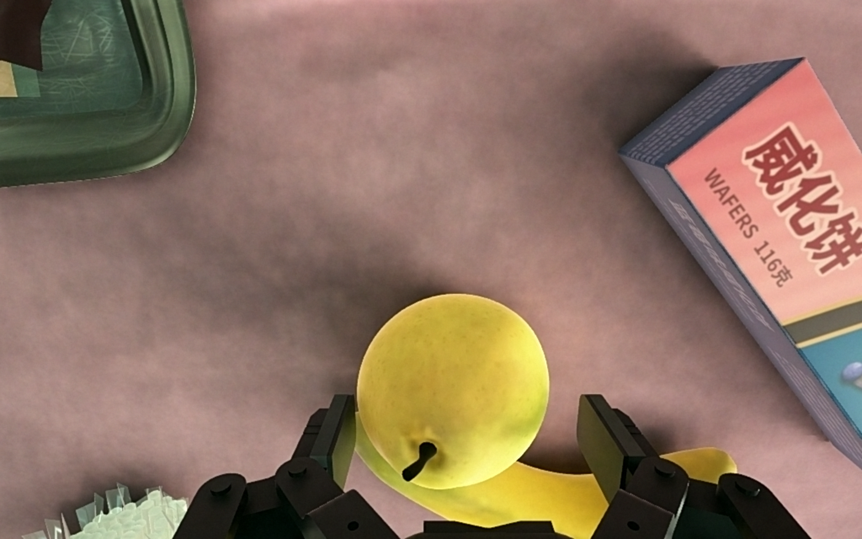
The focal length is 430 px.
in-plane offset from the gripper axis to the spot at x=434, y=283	1.2 centimeters to the left and 3.9 centimeters up
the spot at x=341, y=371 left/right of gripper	Left
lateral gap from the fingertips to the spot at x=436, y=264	1.1 centimeters to the left
